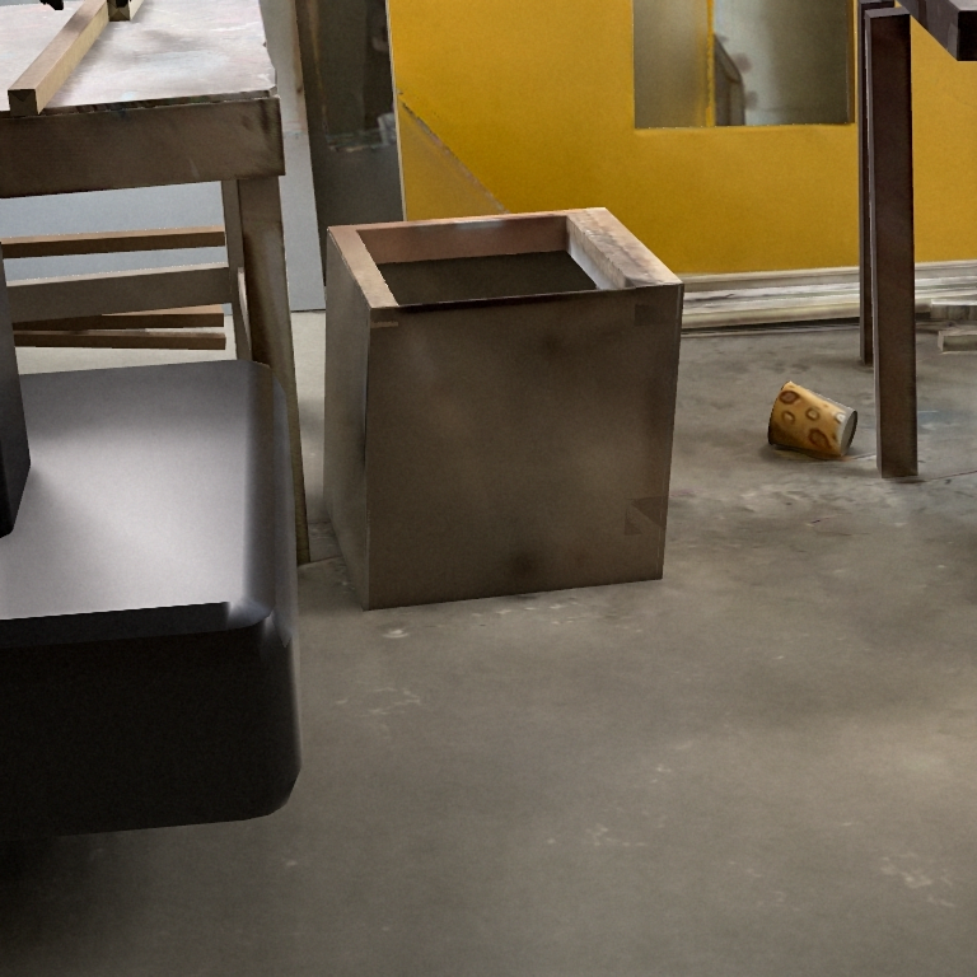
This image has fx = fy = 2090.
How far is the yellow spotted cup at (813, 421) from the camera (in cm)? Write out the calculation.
Real size ≈ 6.6 cm
Opposite edges: (804, 448), (822, 395)
Apparent size = √((822 - 804)² + (448 - 395)²) = 56 px
Depth = focal length · real size / apparent size = 2090 · 6.6 / 56 = 246.3 cm
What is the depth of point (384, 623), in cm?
207.6
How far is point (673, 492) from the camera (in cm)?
238.5
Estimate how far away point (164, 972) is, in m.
1.535
